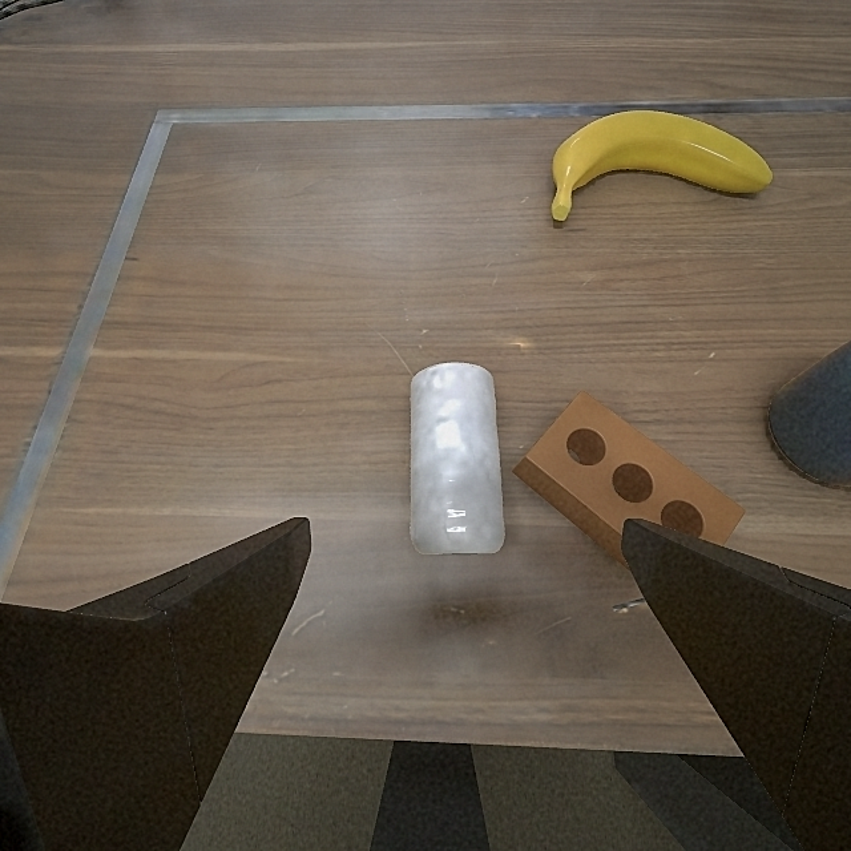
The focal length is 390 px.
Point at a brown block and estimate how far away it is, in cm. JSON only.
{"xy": [585, 418], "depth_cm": 20.9}
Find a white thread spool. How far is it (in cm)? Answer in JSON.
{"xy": [439, 435], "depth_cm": 19.8}
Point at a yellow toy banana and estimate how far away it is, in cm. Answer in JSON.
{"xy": [662, 134], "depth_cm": 28.9}
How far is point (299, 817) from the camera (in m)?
0.894
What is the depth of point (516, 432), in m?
0.248
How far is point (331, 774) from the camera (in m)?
0.918
